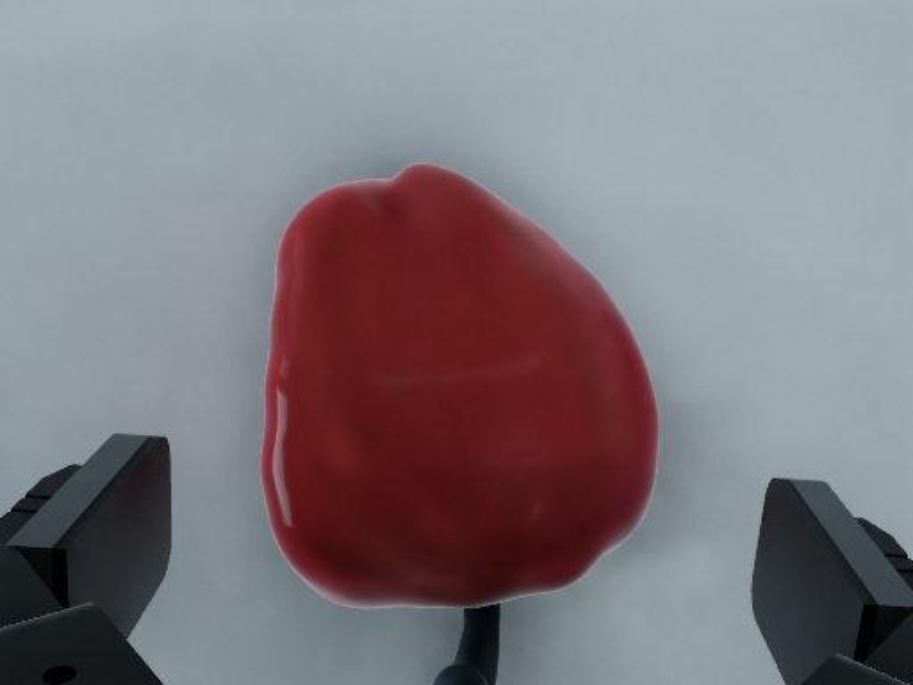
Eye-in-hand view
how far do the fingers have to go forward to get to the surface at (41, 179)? ~73 mm.
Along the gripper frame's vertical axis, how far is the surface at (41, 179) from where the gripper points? Up by 39 mm.
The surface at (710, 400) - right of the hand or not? Yes.
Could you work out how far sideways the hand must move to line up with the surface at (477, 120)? Right by 1 mm.
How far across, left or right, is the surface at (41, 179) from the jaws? Left by 90 mm.
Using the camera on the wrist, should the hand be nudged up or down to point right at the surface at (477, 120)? Up.
